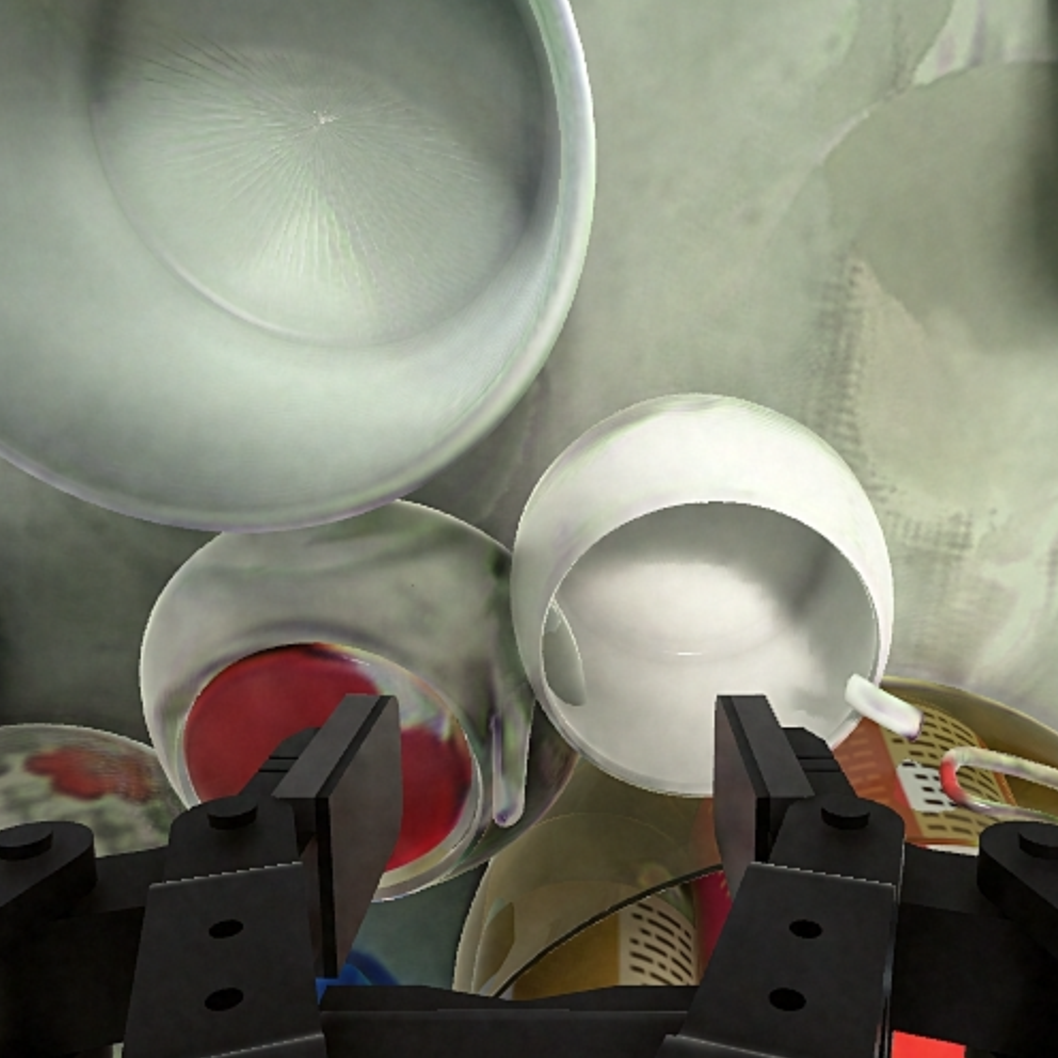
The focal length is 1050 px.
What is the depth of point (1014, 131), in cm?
29.0
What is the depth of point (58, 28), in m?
0.267
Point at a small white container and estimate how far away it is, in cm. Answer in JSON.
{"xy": [758, 574], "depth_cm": 34.2}
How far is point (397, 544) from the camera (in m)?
0.285
